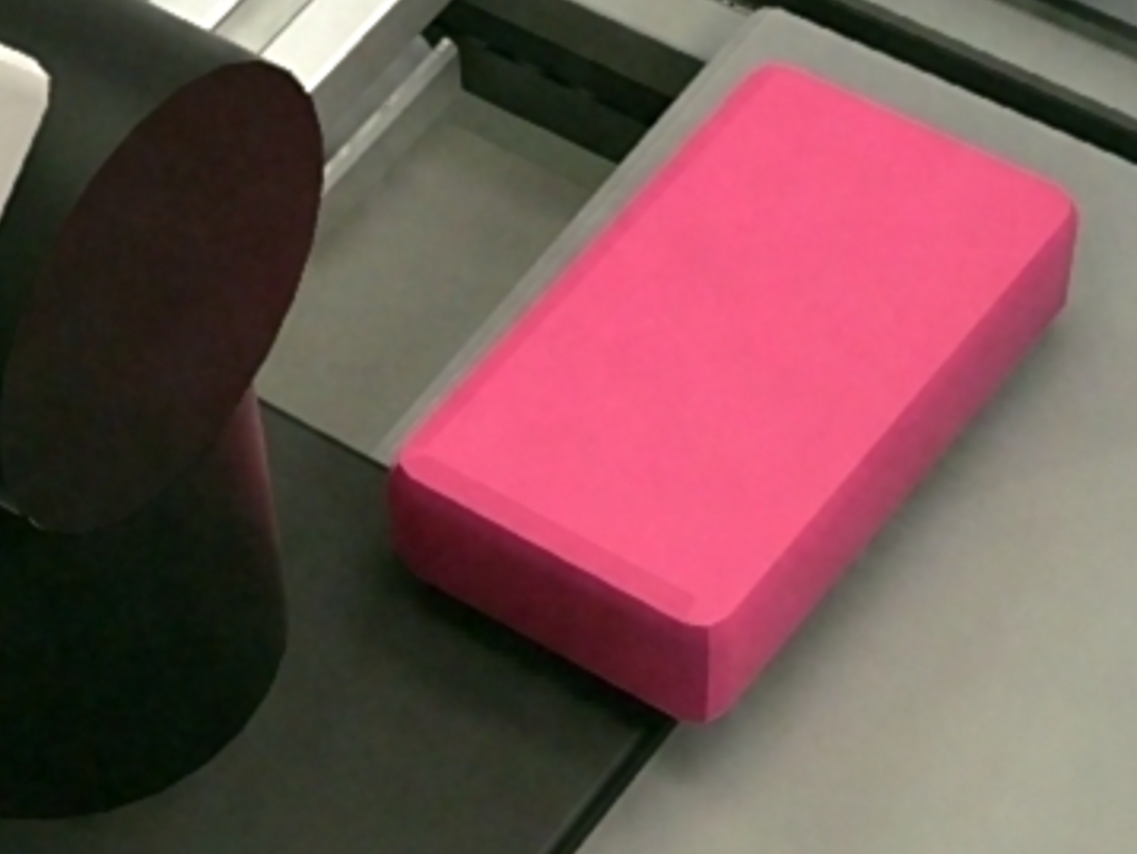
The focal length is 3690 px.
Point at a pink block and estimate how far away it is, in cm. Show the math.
Pixel: (779, 309)
Edges: (584, 254), (892, 510)
Apparent span = sqrt((892 - 584)^2 + (510 - 254)^2) = 400 px
Physical span: about 4.6 cm
Distance = focal length * physical span / apparent span = 3690 * 4.6 / 400 = 42.4 cm
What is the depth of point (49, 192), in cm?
33.4
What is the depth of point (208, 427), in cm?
37.4
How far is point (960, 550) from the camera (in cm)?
42.3
